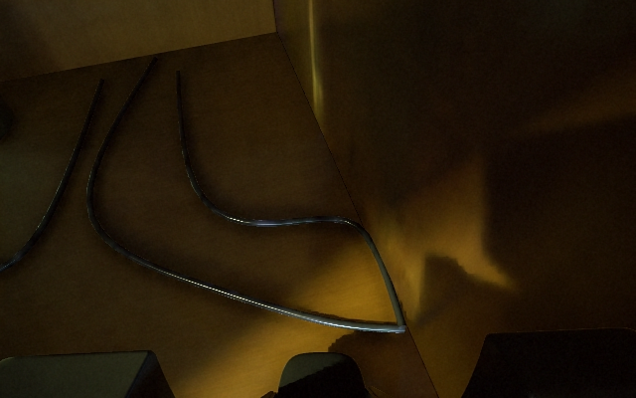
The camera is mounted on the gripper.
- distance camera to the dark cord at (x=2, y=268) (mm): 207
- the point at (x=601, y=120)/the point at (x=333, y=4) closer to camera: point at (x=601, y=120)
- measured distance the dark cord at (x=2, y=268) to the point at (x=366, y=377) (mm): 187
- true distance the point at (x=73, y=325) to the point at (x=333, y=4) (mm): 187
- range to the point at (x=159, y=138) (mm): 267
